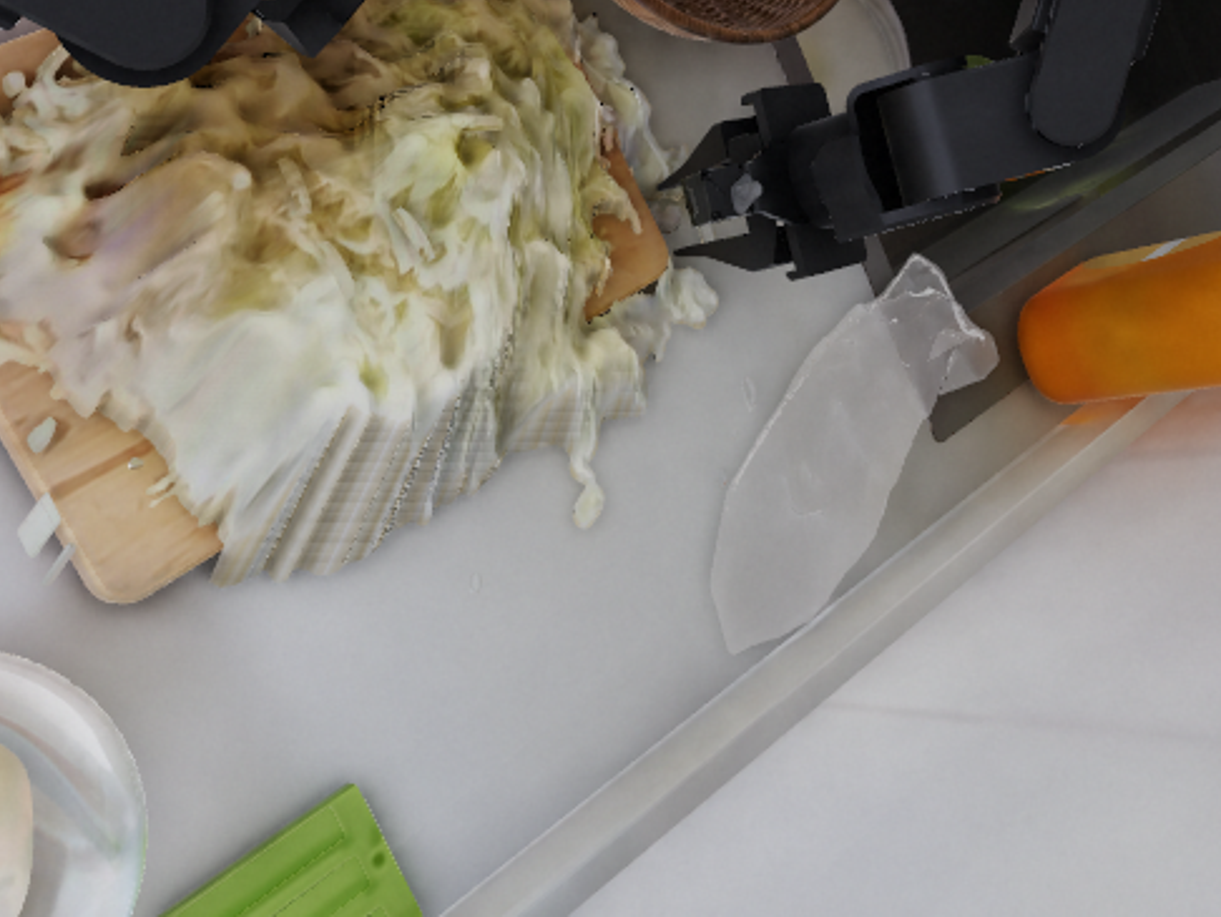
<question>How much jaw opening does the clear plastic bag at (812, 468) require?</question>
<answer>About 9 centimetres.</answer>
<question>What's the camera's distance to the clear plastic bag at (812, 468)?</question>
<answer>About 93 centimetres.</answer>
